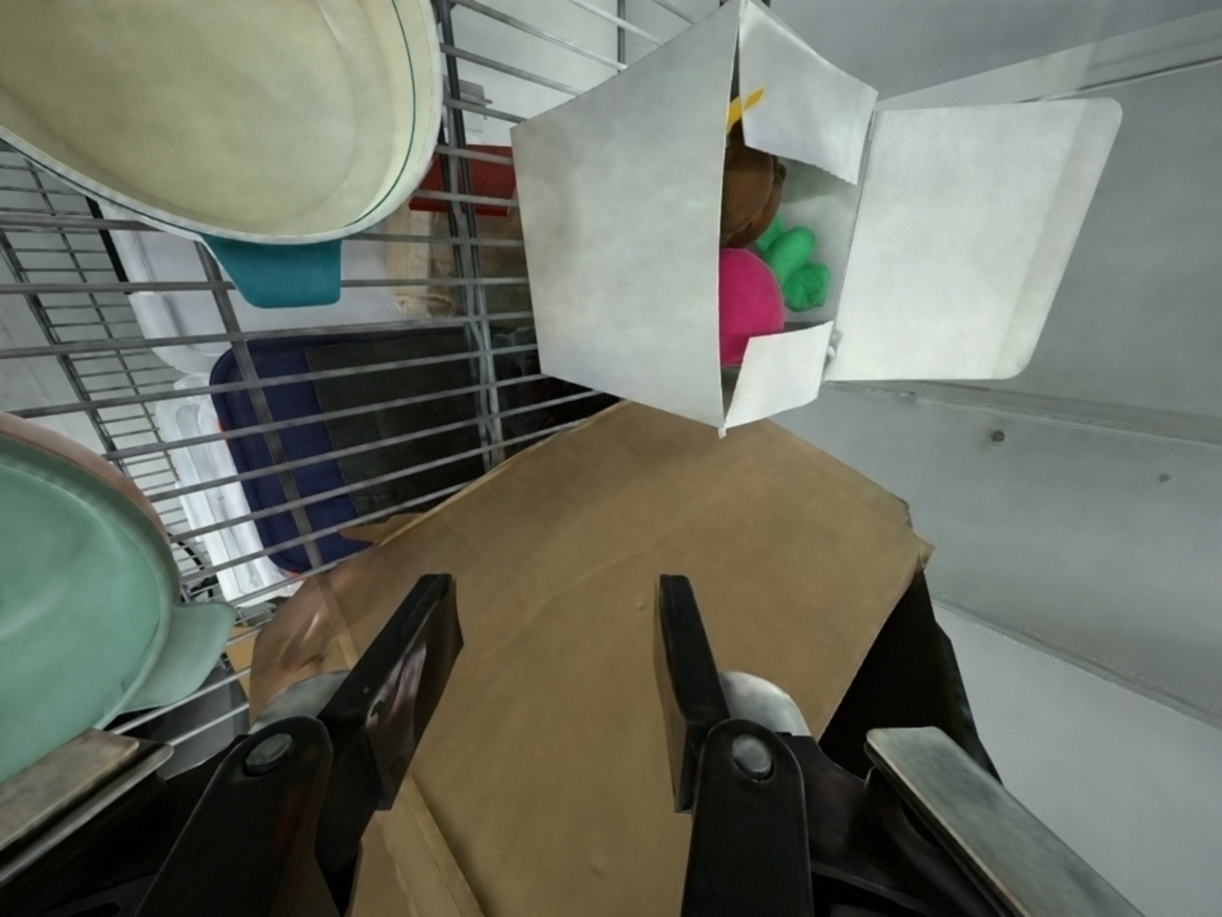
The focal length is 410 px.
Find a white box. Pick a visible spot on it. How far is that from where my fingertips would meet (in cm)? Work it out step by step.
Where the fingertips would meet: pixel (556, 606), depth ≈ 10.1 cm
White box: pixel (647, 207), depth ≈ 17.2 cm
Forward = object depth − fingertip depth = 17.2 − 10.1 = 7.1 cm
Right of the fingertips ≈ 2.8 cm
Down from the fingertips ≈ -14.0 cm
Distance = √(forward² + right² + down²) = √(7.1² + 2.8² + (-14.0)²) = 15.9 cm
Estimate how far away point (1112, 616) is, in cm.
70.4
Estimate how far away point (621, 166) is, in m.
0.176
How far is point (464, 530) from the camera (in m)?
0.234
